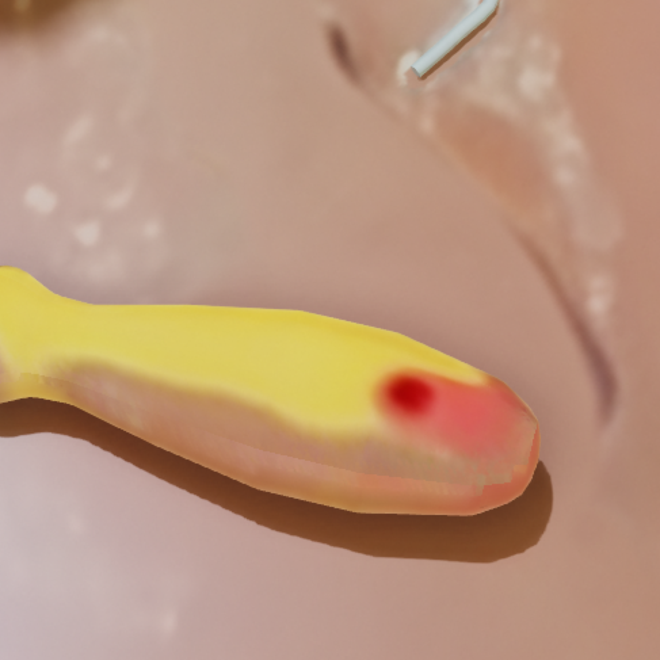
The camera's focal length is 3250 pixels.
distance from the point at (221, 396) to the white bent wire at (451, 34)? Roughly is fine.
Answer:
0.08 metres.
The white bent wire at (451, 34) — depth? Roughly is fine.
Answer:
0.53 metres.
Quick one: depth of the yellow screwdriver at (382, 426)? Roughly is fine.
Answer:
0.48 metres.
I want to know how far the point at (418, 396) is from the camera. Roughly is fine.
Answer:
0.48 metres.
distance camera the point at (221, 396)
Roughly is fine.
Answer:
0.48 metres.
